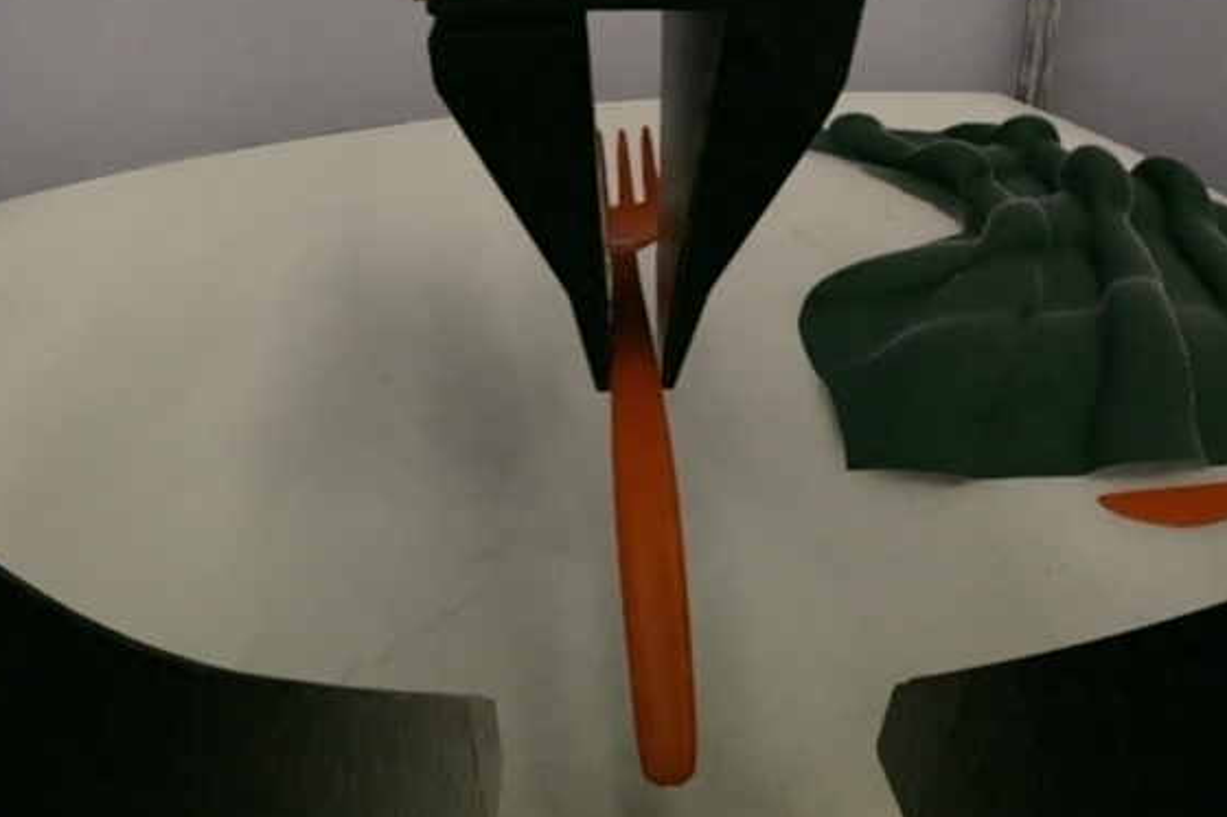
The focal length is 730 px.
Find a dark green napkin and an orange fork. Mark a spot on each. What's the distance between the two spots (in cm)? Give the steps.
Dark green napkin: pixel (956, 329), depth: about 23.9 cm
Orange fork: pixel (656, 695), depth: about 9.5 cm
Gap in the image plane: about 12.8 cm
Depth gap = 23.9 - 9.5 = 14.4 cm
Distance = sqrt(gap in the image plane^2 + depth gap^2) = sqrt(12.8^2 + 14.4^2) = 19.3 cm
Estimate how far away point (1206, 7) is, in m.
0.47
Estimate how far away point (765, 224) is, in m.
0.35
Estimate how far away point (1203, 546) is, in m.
0.16
